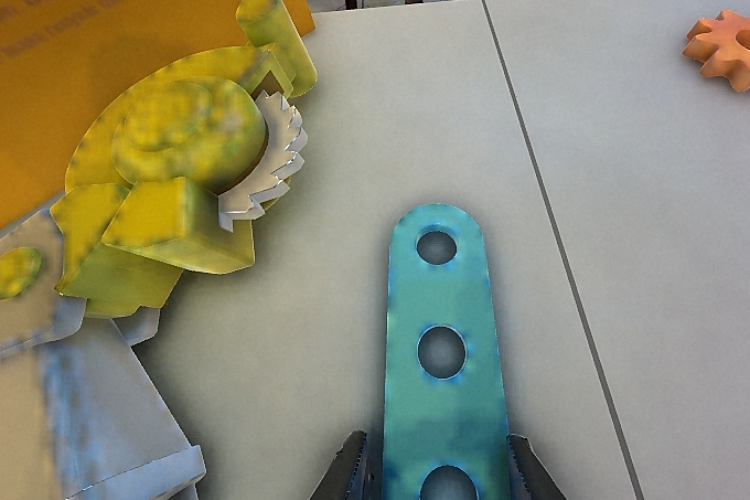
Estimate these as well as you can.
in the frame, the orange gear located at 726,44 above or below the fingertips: above
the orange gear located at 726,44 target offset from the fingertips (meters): right by 0.142, up by 0.123 and forward by 0.109
